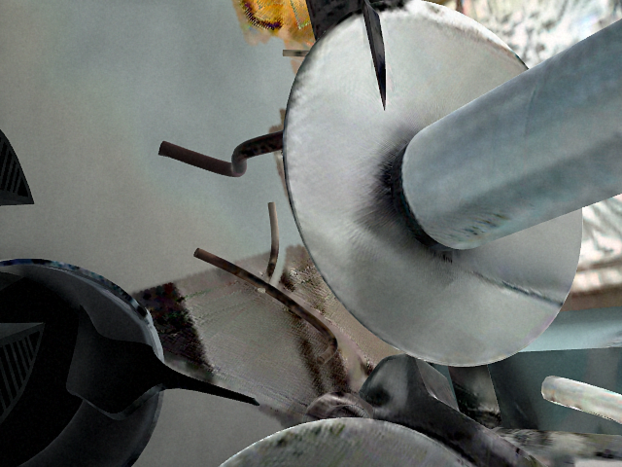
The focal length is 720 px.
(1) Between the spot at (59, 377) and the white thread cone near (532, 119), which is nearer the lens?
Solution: The white thread cone near (532, 119).
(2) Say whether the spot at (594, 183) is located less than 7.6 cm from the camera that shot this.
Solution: No.
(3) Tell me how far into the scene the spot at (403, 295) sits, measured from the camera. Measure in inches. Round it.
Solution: 9 in.
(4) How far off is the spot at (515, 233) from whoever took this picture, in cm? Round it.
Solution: 25 cm.
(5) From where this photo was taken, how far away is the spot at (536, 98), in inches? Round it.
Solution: 7 in.
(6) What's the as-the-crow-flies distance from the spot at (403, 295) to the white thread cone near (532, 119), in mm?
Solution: 69 mm.
